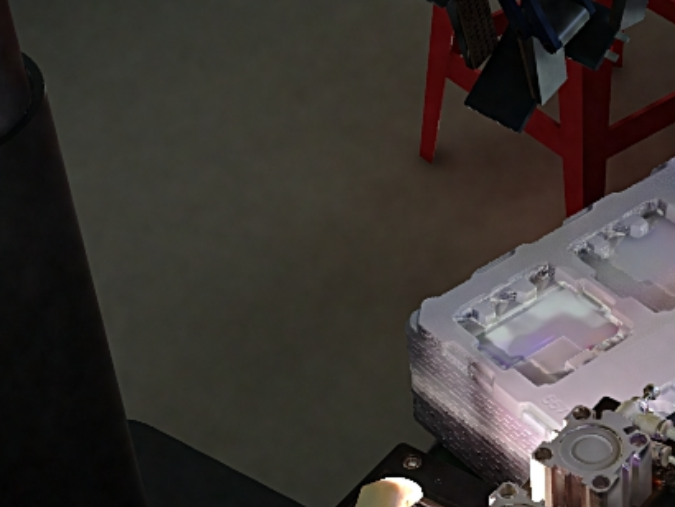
What distance is the surface at [137, 280] from the camera at? Answer: The picture puts the surface at [137, 280] at a depth of 8.7 feet.
Am I right that the surface at [484, 101] is closer to the camera than the surface at [316, 239], or not? True or false? Answer: true
Estimate the distance between the camera and the surface at [282, 185]. Answer: From the viewpoint of this photo, the surface at [282, 185] is 9.1 feet away.
Work out which of the surface at [173, 412] and the surface at [618, 203] is closer to the camera. Answer: In the depth comparison of the surface at [173, 412] and the surface at [618, 203], the closer one is the surface at [618, 203].
If I'm looking through this camera, how far away is the surface at [257, 466]? Answer: The surface at [257, 466] appears at a camera distance of 7.7 feet.
How far apart are the surface at [484, 101] and the surface at [282, 185] in real space, point to point? Answer: The straight-line distance between the surface at [484, 101] and the surface at [282, 185] is 5.8 feet.
